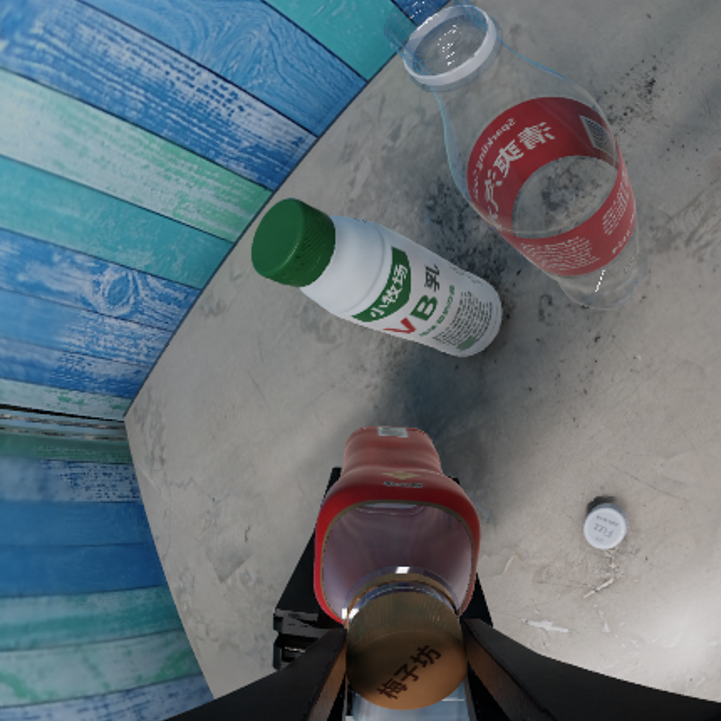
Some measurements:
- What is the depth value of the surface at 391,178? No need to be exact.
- approx. 17 inches
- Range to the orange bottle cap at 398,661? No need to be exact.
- approx. 4 inches
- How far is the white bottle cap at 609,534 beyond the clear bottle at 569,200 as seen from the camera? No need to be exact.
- approx. 4 inches
